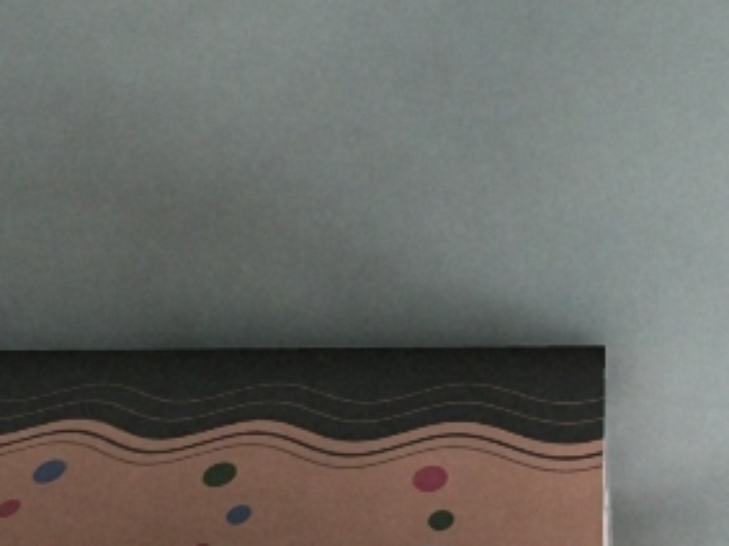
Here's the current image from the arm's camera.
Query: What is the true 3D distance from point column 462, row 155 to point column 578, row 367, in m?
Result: roughly 0.062 meters
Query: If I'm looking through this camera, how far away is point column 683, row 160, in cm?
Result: roughly 20.2 centimeters
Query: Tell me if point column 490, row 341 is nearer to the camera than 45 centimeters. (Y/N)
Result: Y
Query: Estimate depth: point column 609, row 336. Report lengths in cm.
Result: roughly 23.4 centimeters
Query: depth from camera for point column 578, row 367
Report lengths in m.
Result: roughly 0.230 meters
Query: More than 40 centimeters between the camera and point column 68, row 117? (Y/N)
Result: N
